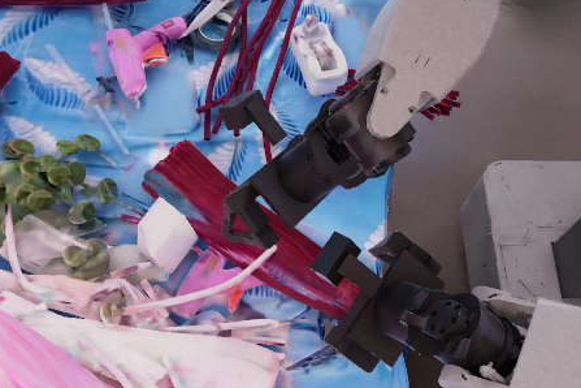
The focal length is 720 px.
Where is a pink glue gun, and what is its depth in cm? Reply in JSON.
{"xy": [129, 72], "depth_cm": 89.6}
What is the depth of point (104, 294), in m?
0.77
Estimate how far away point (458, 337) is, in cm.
58.8
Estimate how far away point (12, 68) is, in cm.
86.8
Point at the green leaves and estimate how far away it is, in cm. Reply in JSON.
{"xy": [48, 198], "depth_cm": 78.9}
